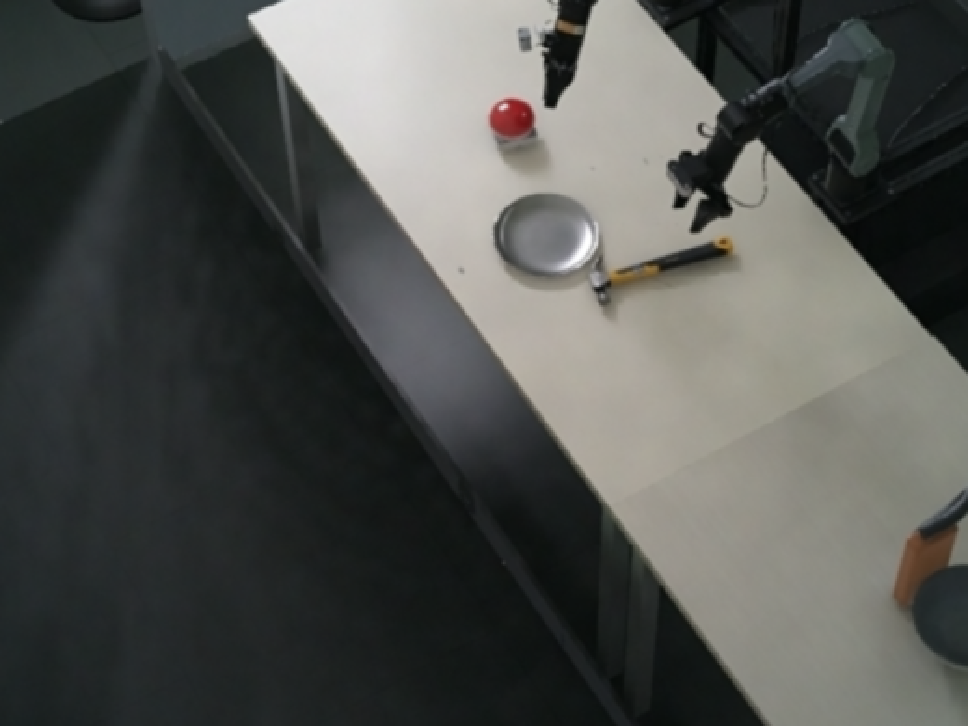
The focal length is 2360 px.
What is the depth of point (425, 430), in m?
5.049
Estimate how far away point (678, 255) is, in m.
4.424
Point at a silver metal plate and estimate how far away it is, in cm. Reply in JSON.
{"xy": [520, 235], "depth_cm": 449.4}
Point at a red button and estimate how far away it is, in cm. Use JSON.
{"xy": [522, 118], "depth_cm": 457.5}
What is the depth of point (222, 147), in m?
5.568
